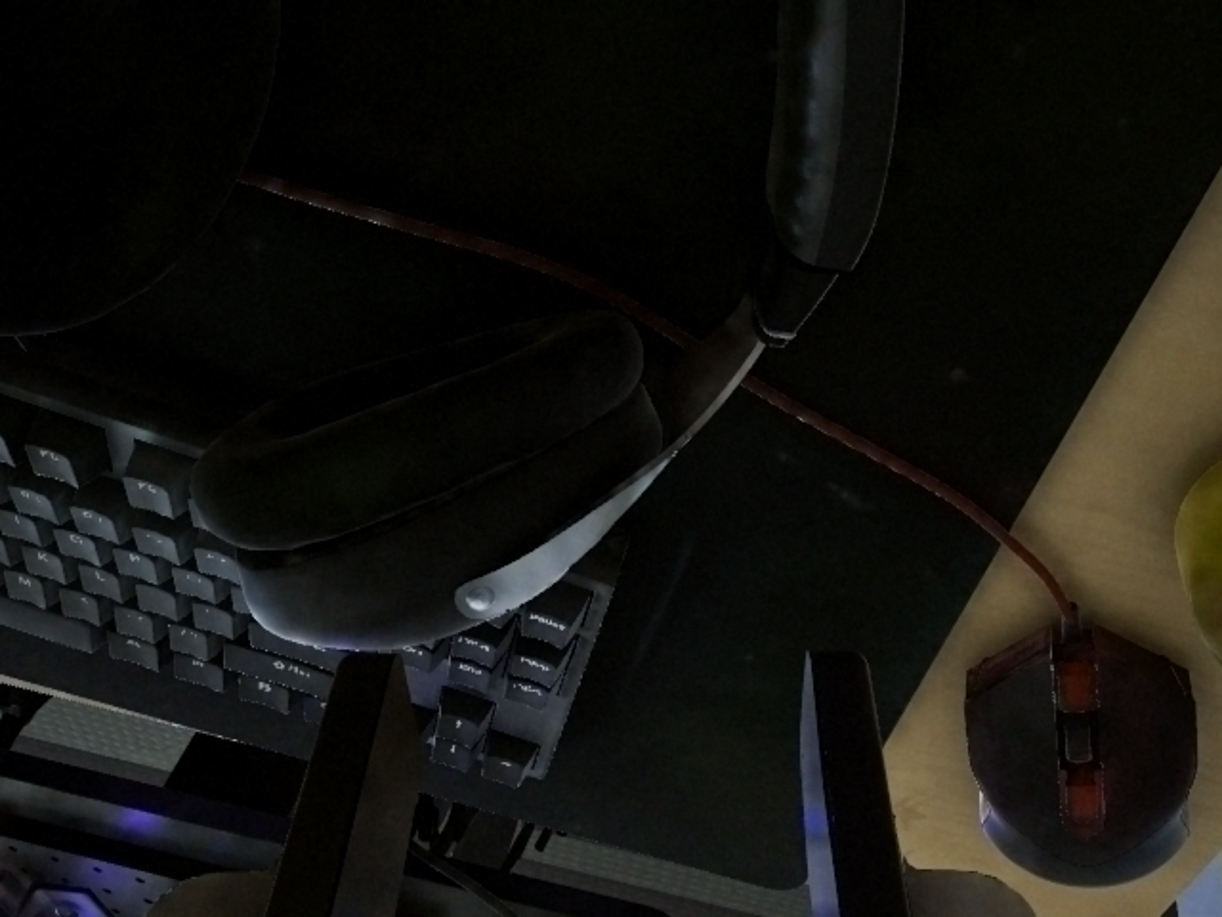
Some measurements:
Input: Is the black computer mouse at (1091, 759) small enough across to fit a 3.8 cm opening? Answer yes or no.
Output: no
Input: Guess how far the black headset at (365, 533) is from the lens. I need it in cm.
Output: around 24.2 cm
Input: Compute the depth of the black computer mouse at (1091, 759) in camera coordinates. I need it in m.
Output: around 0.348 m
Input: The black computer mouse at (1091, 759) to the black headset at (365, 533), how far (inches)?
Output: around 9.0 in
